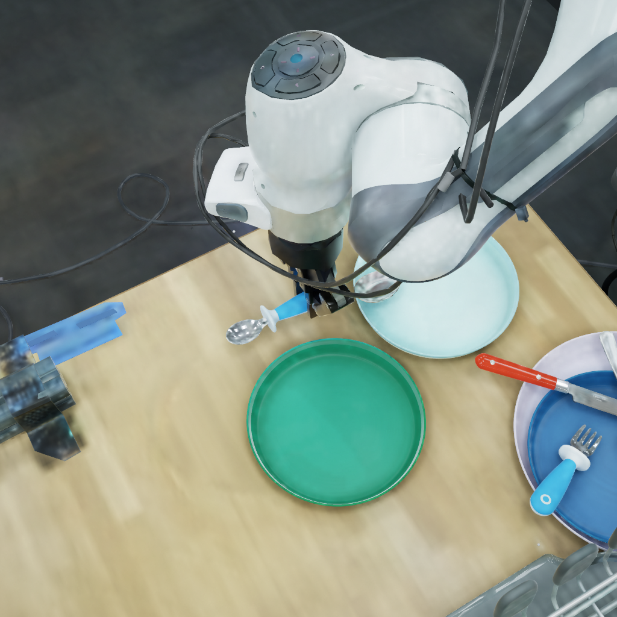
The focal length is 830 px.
I need to know which of pixel (402, 214) and the blue handled utensil at (248, 333) is farther from the camera. -> blue handled utensil at (248, 333)
Camera-to-green plate at (337, 409) range in m? Leave out the unit. -> 0.880
What is the depth separation between pixel (522, 217) and pixel (219, 176), the farther of the two in m? Leave out the unit. -> 0.172
Depth of the red handled utensil at (482, 362) from the viewer in m? Leave out the unit. -> 0.860
Depth estimate for pixel (375, 392), please. In m, please. Leave out the unit. -> 0.890
What's the distance to pixel (364, 287) from the camera position in m? Leave out the unit. -> 0.941
